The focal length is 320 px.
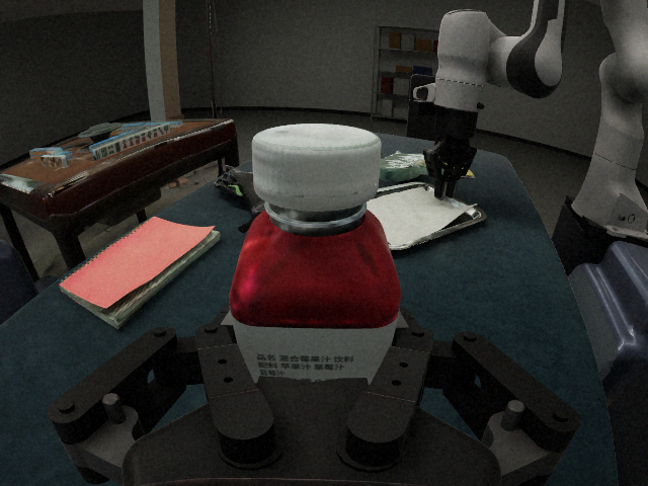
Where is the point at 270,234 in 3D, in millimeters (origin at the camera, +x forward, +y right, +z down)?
(102, -17, -3)

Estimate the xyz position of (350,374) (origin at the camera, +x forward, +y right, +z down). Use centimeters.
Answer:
(11.2, 1.0, 4.8)

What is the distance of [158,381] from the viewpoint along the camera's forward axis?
10.0 centimetres

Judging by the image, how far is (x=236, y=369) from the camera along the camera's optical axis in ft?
0.26

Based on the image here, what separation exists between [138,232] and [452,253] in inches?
19.21

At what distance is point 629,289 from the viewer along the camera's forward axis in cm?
37.6

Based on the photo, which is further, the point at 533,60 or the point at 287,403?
the point at 533,60

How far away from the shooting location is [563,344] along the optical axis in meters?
0.29

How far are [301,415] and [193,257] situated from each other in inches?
15.25

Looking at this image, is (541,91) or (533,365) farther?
(541,91)

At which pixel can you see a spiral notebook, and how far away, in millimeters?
(117, 278), 352 millimeters

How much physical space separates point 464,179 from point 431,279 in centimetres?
44.4

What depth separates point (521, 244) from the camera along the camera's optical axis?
475 mm

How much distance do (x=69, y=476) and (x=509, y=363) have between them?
0.31 m

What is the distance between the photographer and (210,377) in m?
0.07

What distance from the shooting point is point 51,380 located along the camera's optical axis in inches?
8.99

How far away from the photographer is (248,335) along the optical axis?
0.336ft

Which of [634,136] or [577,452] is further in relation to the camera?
[634,136]
